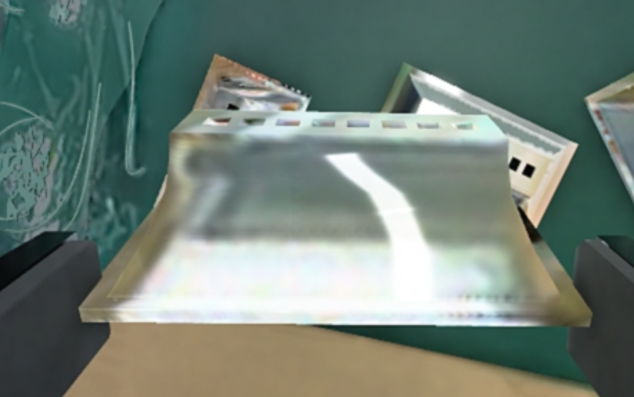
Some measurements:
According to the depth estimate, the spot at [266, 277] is 7 cm from the camera.
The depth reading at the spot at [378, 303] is 7 cm.
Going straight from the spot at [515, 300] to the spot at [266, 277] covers 3 cm.
